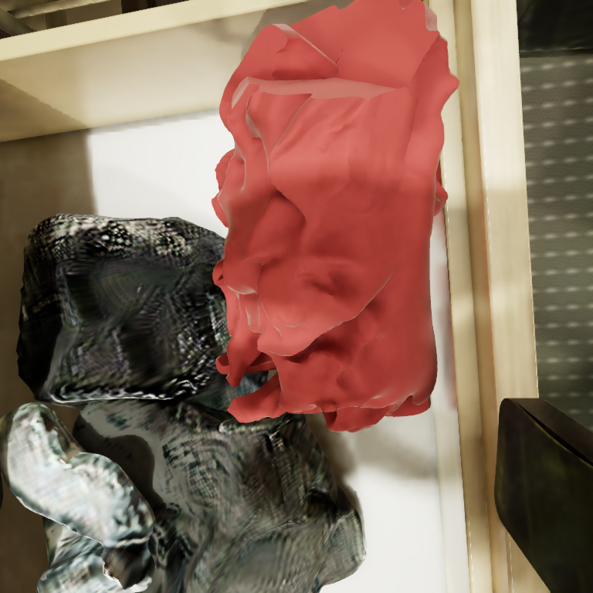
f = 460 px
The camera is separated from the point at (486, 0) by 19.8 cm.
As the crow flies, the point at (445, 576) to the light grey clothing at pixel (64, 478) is 32.6 cm.
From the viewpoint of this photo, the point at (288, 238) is 19.7 cm away.
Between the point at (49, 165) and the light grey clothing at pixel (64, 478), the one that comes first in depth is the light grey clothing at pixel (64, 478).
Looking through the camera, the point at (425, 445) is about 39.6 cm away.
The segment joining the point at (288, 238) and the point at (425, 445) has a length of 27.6 cm.
